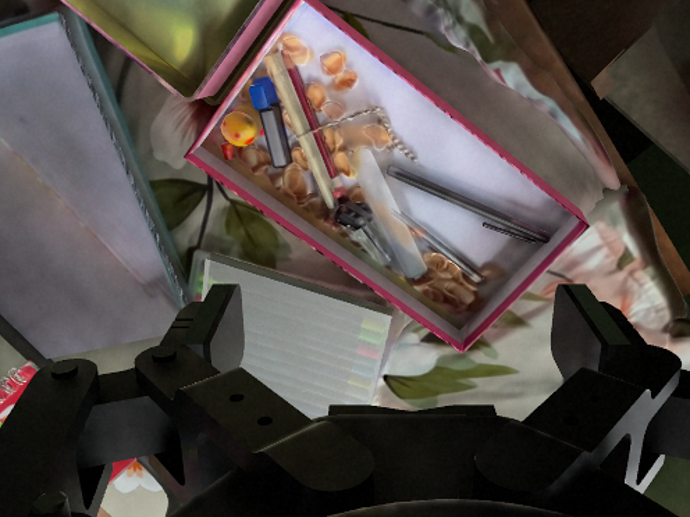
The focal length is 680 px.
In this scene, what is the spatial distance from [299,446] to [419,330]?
0.527 meters

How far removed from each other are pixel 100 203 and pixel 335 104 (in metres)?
0.220

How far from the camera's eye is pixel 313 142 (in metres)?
0.550

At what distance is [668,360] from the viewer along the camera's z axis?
0.449 feet

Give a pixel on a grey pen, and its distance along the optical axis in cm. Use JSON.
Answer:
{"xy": [440, 189], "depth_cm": 55.1}

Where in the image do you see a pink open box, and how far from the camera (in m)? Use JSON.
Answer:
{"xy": [294, 84], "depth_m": 0.526}

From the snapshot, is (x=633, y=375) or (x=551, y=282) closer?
(x=633, y=375)

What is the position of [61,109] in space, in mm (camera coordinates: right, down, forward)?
(-228, -120, 552)

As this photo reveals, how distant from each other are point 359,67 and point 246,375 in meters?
0.433

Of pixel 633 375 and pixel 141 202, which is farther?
pixel 141 202

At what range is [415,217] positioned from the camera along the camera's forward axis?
1.879 feet

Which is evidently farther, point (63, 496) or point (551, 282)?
point (551, 282)

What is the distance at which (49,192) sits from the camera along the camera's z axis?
0.586m

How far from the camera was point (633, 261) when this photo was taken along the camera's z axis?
2.000ft

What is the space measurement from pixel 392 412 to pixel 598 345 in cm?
5.3

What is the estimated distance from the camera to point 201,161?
53.7 cm

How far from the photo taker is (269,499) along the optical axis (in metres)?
0.103

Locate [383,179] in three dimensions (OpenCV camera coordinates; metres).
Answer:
(0.032, -0.065, 0.556)

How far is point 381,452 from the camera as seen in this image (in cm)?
11.3
